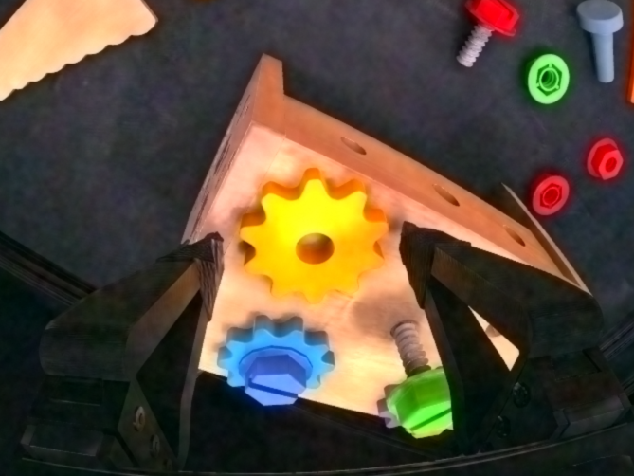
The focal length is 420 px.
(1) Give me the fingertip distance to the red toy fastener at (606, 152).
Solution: 26.6 cm.
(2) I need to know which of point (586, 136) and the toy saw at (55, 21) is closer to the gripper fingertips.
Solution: The toy saw at (55, 21).
